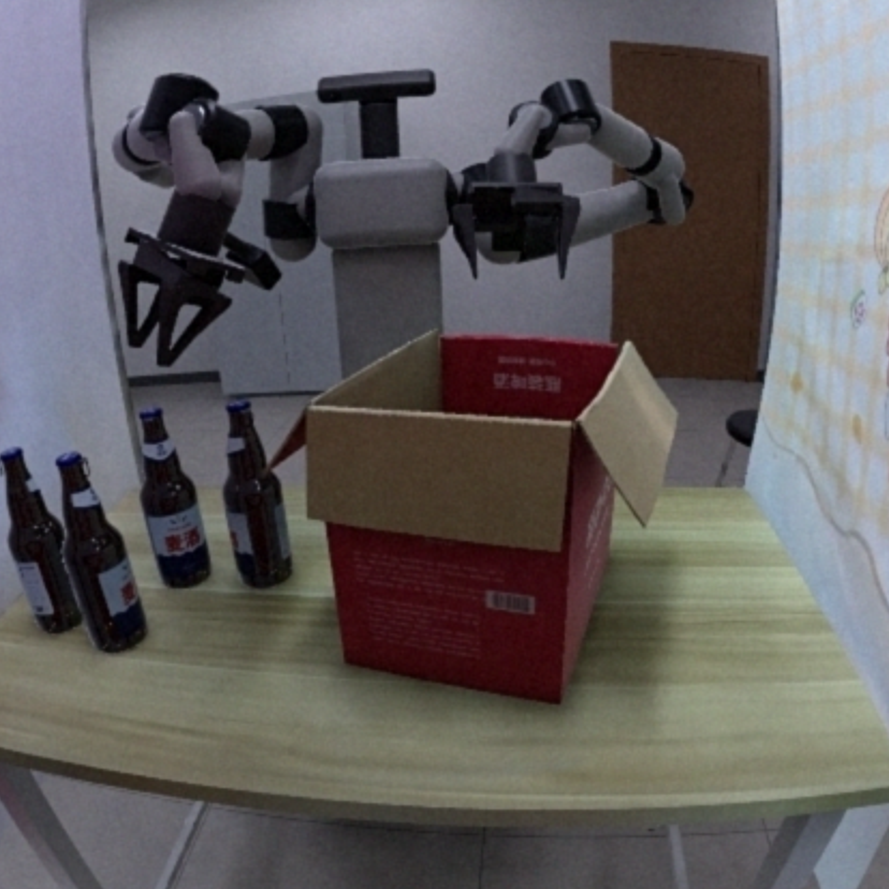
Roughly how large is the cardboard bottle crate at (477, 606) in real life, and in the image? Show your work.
Actual size ≈ 34.9 cm
Edge pixels: (270, 459), (611, 528)
Size in the image = √((611 − 270)² + (528 − 459)²) = 348 px
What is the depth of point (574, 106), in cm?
67.8
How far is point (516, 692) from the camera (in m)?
0.613
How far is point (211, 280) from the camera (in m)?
0.535
